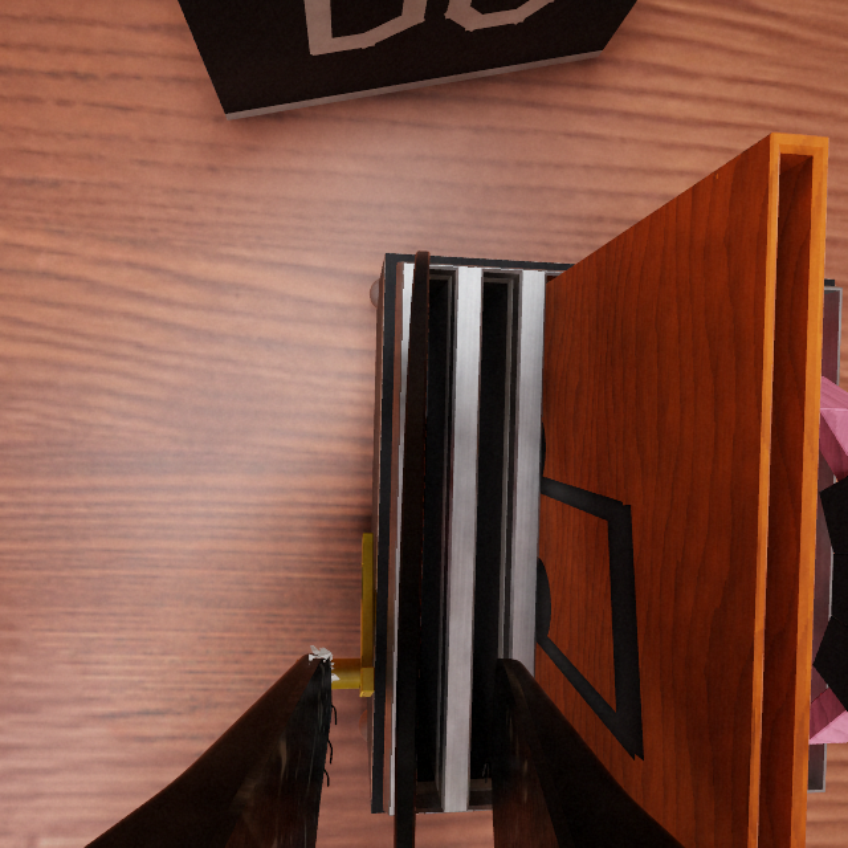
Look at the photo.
In the direction the fingers point, how far is the sleeve at <628, 660> ahead of the jaws?
2.2 cm in the pointing direction.

Estimate how much forward motion is left before the fingertips draw level with the spot at pixel <843, 338>.
Approx. 17.3 cm.

How far should the hand move laterally to line up with the sleeve at <628, 660>?
Maybe 4.1 cm right.

Compute the displacement from the fingertips to the spot at pixel <163, 101> in the end-effector frame.
You'd move 9.2 cm left, 10.0 cm up and 16.4 cm forward.

